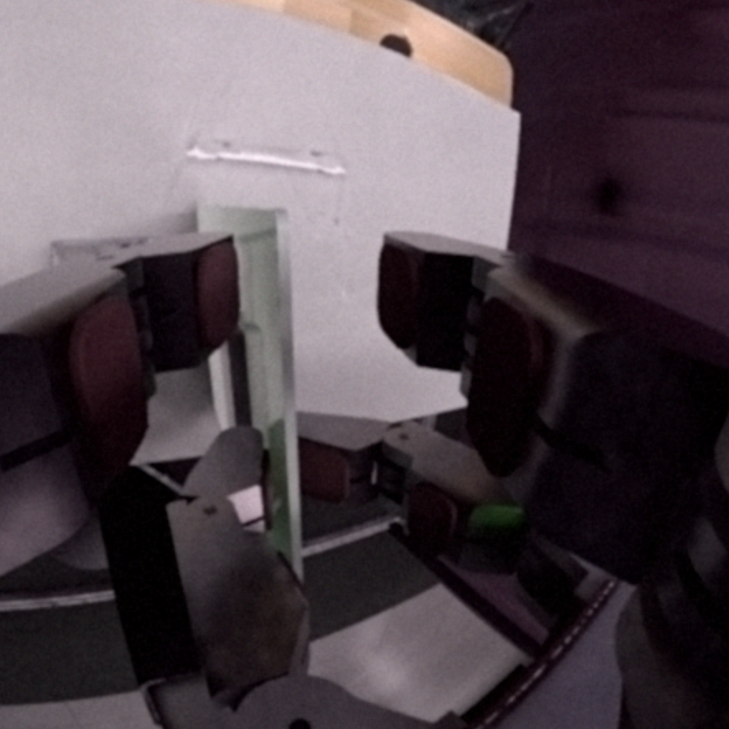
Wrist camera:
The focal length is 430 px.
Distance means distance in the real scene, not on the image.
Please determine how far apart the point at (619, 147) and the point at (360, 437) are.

1455 mm or so.

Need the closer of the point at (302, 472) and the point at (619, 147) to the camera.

I'd say the point at (302, 472).

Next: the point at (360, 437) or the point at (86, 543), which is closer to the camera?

The point at (360, 437), by the look of it.

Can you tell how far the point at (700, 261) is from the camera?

I'd say 1000 mm.

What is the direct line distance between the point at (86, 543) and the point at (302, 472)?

About 897 mm apart.

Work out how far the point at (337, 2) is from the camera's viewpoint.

Around 380 mm.

